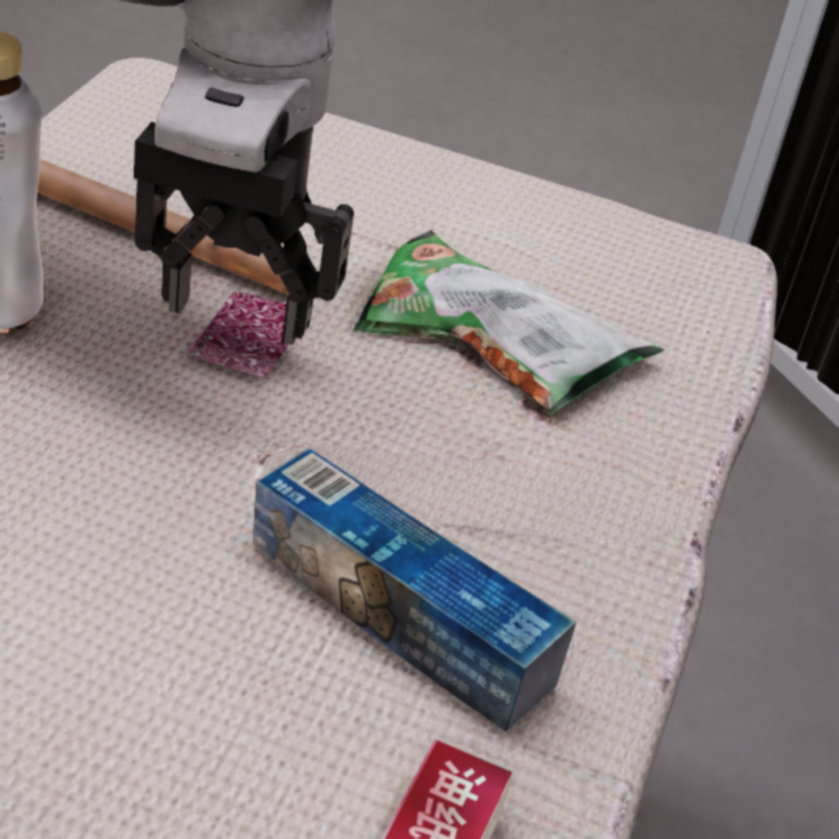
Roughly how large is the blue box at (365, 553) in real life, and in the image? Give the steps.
True size ≈ 20.1 cm
Opposite edges: (260, 479), (555, 687)
Size in the image = √((555 − 260)² + (687 − 479)²) = 361 px
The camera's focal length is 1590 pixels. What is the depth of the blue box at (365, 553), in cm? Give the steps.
Depth = focal length × true size / size in the image = 1590 × 20.1 / 361 = 88.5 cm
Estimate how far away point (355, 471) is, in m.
1.00
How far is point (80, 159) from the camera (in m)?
1.24
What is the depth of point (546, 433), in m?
1.06
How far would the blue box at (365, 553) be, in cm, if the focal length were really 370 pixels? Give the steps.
Depth = focal length × true size / size in the image = 370 × 20.1 / 361 = 20.6 cm
